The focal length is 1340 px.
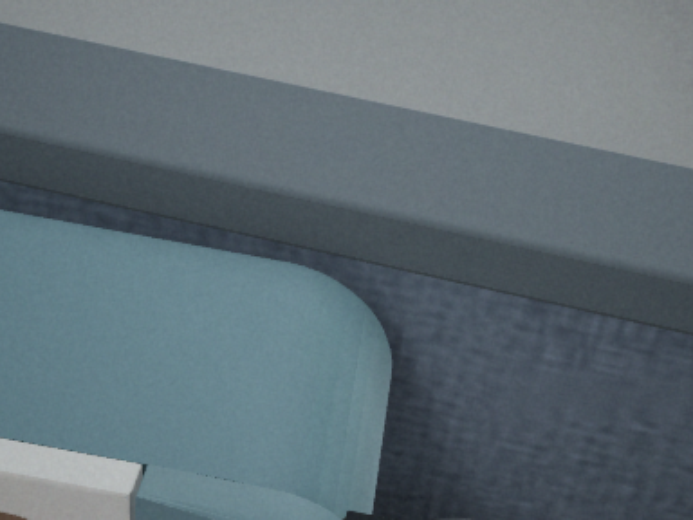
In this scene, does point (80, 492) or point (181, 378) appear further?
point (181, 378)

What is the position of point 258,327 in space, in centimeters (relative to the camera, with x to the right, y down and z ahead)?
(-2.6, 2.0, 39.1)

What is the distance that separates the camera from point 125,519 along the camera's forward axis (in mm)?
352

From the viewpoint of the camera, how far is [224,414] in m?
0.366

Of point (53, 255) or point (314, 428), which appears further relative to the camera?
point (53, 255)

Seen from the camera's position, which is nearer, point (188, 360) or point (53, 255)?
point (188, 360)

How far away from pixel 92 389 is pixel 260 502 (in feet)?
0.193

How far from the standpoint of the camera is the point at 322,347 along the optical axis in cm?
39.3

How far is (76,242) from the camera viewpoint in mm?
409

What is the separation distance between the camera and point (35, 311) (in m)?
0.387

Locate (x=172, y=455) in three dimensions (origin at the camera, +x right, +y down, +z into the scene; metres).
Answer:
(-0.046, 0.052, 0.354)

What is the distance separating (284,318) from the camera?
39.5 cm

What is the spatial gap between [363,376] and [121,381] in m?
0.073

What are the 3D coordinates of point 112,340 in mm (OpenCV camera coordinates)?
(-67, 23, 382)

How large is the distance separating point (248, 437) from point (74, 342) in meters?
0.059

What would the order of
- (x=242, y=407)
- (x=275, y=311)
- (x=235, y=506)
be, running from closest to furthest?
1. (x=235, y=506)
2. (x=242, y=407)
3. (x=275, y=311)

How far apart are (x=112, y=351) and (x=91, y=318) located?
1.4 centimetres

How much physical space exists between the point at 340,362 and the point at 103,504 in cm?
8.3

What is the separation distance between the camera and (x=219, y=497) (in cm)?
34.7

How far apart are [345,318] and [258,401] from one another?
48mm

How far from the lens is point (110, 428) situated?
0.359 m

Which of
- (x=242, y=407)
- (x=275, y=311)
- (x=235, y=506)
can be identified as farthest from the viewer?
(x=275, y=311)

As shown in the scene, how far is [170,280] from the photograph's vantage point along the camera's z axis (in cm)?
40.1
